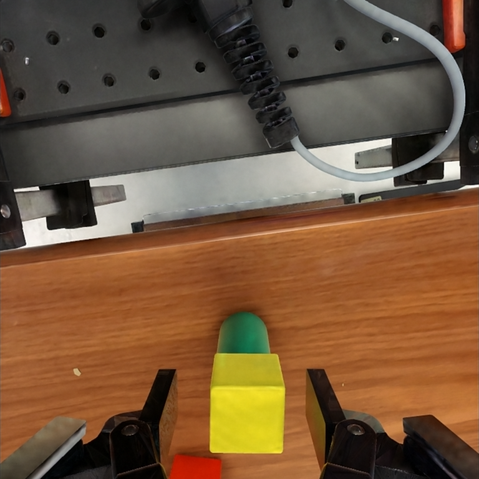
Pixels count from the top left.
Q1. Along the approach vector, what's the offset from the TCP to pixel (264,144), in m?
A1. 0.086m

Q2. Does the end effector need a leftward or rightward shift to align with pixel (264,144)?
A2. Right

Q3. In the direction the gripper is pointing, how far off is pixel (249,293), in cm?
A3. 7.8cm

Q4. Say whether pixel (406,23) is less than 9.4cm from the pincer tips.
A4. Nope

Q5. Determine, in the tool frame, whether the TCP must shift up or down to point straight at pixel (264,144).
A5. Up

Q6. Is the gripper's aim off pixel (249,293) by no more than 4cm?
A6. Yep

